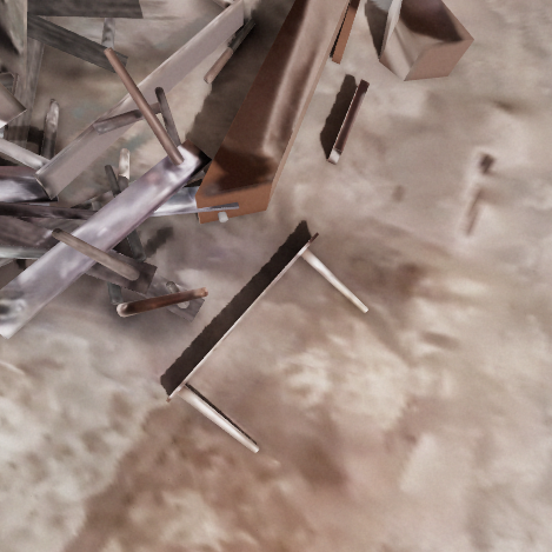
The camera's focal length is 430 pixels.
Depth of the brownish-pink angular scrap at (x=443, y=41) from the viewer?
73.5 cm
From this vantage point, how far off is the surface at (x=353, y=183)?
76.6 cm
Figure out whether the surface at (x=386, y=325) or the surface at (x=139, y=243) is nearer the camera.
the surface at (x=139, y=243)
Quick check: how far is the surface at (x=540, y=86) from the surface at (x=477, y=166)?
23.8 cm
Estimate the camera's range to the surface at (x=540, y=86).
85.7 cm
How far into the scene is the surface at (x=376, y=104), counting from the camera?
80.5 cm
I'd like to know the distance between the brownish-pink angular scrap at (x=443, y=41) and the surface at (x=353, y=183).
26.3 cm
